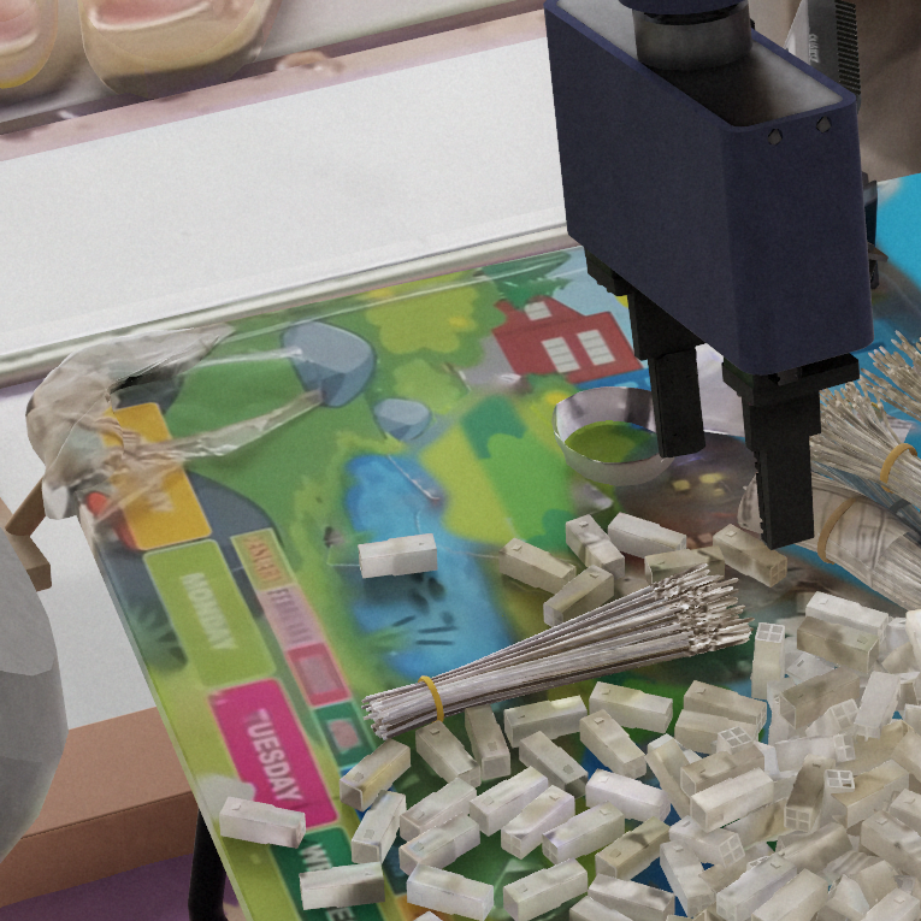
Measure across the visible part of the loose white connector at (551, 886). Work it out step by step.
Actual size ≈ 2.8 cm
Opposite edges: (504, 908), (586, 871)
Size in pixels = √((586 - 504)² + (908 - 871)²) = 90 px
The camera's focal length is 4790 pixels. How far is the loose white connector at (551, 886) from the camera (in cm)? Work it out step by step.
Distance from the camera = focal length × actual size / size in pixels = 4790 × 2.8 / 90 = 149.0 cm
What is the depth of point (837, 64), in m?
1.746
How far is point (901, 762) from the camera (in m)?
1.528
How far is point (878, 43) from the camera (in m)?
2.980
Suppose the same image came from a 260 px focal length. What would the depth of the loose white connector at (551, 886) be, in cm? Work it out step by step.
Distance from the camera = focal length × actual size / size in pixels = 260 × 2.8 / 90 = 8.1 cm
